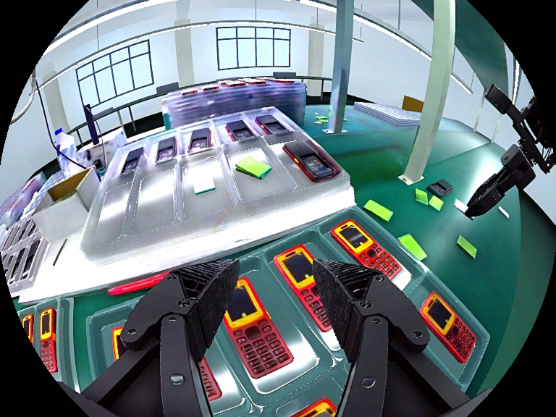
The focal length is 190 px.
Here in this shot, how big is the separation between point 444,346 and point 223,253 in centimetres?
34.3

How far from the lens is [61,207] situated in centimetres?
21.9

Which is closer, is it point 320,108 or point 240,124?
point 240,124

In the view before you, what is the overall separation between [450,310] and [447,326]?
2.6 cm

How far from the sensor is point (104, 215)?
9.97 inches

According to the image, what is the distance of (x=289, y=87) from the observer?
56.7 cm

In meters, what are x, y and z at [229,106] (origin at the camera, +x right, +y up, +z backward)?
(-0.151, 0.313, -0.528)

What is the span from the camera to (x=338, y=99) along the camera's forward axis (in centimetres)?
58.5

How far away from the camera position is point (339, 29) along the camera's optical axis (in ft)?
1.400

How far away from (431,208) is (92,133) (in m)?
1.057

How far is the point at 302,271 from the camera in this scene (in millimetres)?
235

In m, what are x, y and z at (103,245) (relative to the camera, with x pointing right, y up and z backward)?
(-0.251, -0.054, -0.196)

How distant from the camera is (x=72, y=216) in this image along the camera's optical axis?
24.5cm

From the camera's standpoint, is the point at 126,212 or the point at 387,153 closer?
the point at 126,212

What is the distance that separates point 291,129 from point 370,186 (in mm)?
230

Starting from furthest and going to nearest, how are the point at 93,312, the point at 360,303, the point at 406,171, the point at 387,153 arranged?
1. the point at 387,153
2. the point at 406,171
3. the point at 93,312
4. the point at 360,303

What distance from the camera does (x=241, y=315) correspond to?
19.1 centimetres
